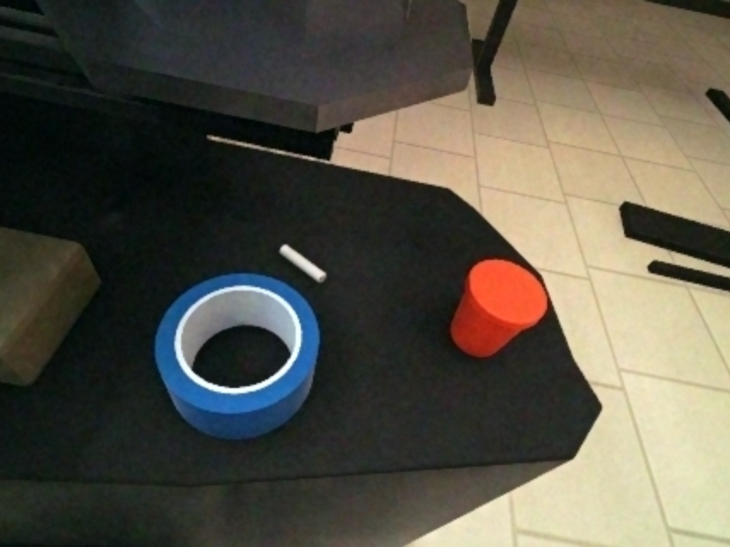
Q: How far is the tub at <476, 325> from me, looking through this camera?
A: Roughly 31.0 cm
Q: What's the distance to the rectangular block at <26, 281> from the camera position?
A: Roughly 25.5 cm
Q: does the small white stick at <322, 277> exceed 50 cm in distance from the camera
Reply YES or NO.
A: NO
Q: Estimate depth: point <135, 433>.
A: Roughly 25.8 cm
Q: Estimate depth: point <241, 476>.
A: Roughly 25.5 cm
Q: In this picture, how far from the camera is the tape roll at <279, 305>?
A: Roughly 28.7 cm
